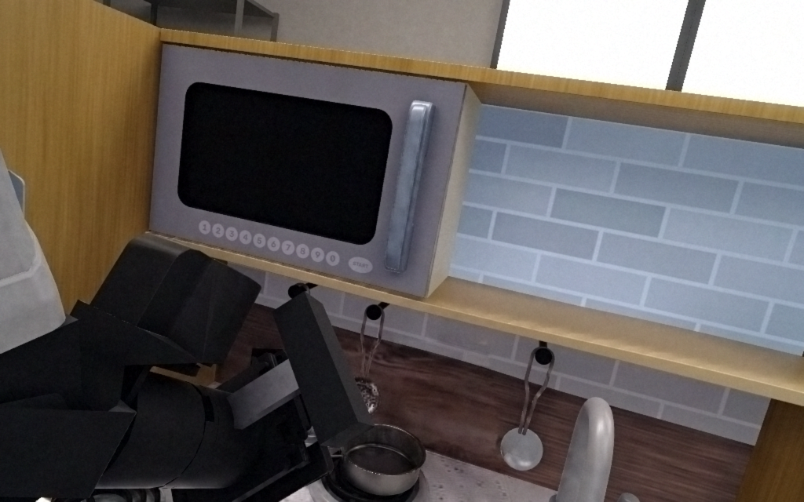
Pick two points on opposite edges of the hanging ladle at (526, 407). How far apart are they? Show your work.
Real size ≈ 14.2 cm
Endpoints: (518, 469), (534, 348)
Apparent size = √((534 - 518)² + (469 - 348)²) = 122 px
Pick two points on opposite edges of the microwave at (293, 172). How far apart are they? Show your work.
Real size ≈ 19.3 cm
Endpoints: (276, 261), (315, 63)
Apparent size = √((315 - 276)² + (261 - 63)²) = 202 px
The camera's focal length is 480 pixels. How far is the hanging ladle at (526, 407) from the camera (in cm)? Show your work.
Depth = focal length · real size / apparent size = 480 · 14.2 / 122 = 55.9 cm
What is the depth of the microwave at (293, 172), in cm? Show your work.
Depth = focal length · real size / apparent size = 480 · 19.3 / 202 = 45.9 cm
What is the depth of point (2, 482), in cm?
16.1
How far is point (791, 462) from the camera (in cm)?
45.6
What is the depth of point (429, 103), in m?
0.403
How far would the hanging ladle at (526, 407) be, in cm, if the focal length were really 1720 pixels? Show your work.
Depth = focal length · real size / apparent size = 1720 · 14.2 / 122 = 200.2 cm
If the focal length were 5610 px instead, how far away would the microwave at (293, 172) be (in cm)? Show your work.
Depth = focal length · real size / apparent size = 5610 · 19.3 / 202 = 536.0 cm
